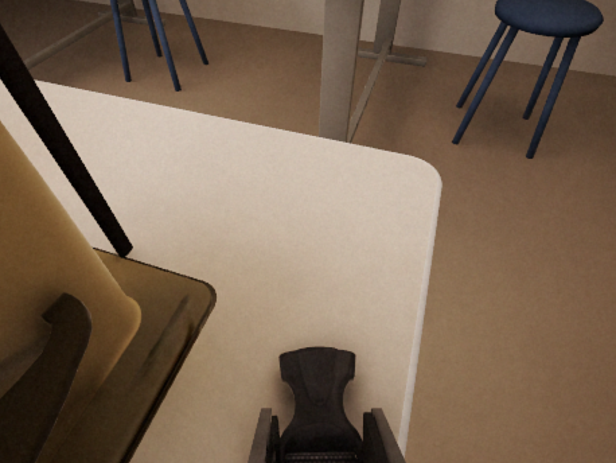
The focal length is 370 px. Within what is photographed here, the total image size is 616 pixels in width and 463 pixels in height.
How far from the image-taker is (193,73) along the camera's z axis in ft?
5.84

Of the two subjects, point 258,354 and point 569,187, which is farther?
point 569,187

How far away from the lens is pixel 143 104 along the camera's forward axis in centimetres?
29.9

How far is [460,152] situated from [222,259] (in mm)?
1400

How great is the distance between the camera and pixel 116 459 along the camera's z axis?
0.458ft

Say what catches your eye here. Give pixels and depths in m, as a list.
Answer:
- black buckle [332,438]: 0.136 m

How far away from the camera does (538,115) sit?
158.4cm

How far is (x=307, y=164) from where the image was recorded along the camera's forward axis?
0.25 meters

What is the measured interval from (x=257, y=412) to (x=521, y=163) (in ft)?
4.93

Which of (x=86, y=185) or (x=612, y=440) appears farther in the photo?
(x=612, y=440)

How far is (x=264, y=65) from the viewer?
6.037 ft

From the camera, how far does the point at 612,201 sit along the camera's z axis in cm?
125.9

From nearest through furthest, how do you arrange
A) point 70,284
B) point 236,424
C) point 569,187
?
point 70,284
point 236,424
point 569,187

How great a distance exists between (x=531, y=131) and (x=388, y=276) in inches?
64.05

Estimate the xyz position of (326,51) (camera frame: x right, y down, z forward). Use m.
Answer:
(0.046, -0.466, 0.955)

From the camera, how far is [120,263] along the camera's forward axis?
0.20m

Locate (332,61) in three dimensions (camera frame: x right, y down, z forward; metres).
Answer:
(0.065, -0.447, 0.968)

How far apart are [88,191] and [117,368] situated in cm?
7.9
